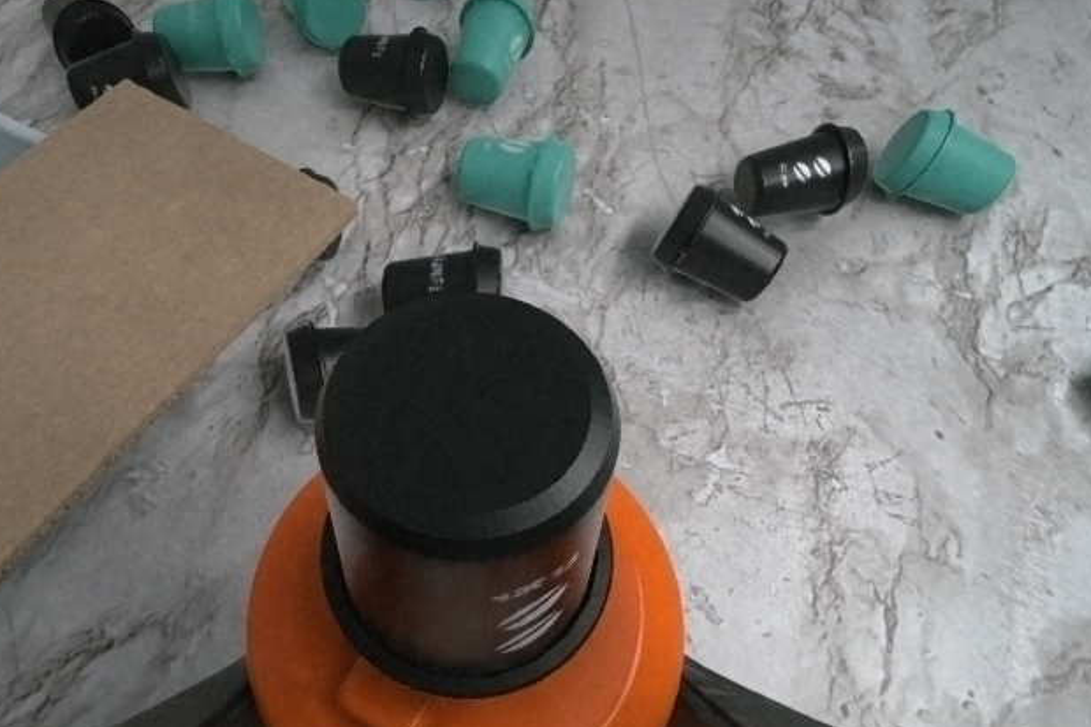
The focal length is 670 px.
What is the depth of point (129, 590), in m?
0.214
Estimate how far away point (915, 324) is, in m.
0.267
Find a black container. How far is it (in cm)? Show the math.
Position in the image: (439, 426)
Edges: (331, 513), (619, 448)
Apparent size = √((619 - 331)² + (513 - 448)²) = 295 px
Real size ≈ 2.4 cm
Depth = focal length × real size / apparent size = 670 × 2.4 / 295 = 5.5 cm
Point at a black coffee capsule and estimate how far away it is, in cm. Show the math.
Position in the image: (822, 162)
Edges: (780, 144), (799, 212)
Apparent size = √((799 - 780)² + (212 - 144)²) = 71 px
Real size ≈ 2.8 cm
Depth = focal length × real size / apparent size = 670 × 2.8 / 71 = 26.4 cm
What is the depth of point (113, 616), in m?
0.210
